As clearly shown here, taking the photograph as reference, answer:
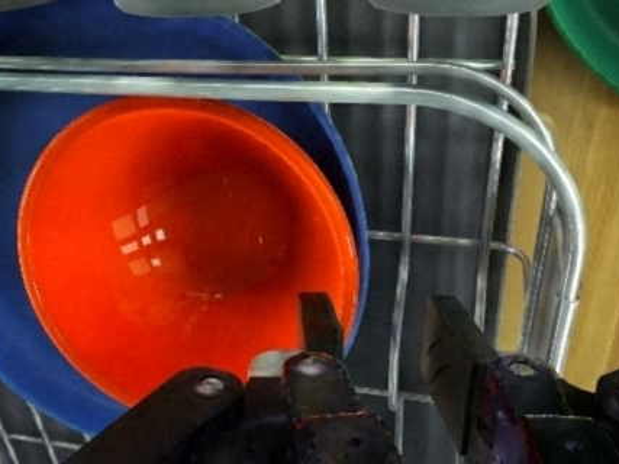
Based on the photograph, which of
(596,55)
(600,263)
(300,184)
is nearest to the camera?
(300,184)

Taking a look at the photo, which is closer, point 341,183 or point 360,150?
point 341,183

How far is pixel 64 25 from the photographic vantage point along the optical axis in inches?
9.47

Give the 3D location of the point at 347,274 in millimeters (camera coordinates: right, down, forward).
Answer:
(11, 12, 192)

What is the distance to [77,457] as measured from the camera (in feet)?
0.309

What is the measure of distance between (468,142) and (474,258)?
53 mm

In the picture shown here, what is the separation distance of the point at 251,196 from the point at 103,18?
0.269ft

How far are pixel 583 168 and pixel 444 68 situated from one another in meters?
0.125

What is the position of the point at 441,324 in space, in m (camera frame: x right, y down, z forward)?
(0.030, 0.021, 0.152)

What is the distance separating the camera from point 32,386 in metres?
0.287

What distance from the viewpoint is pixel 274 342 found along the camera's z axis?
9.33 inches

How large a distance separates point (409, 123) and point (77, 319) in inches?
5.32

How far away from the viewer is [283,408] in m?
0.119

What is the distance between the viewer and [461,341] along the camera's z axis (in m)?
0.142

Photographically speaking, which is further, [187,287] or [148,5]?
[187,287]

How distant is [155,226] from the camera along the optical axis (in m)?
0.252

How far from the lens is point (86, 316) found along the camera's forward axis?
23.6 cm

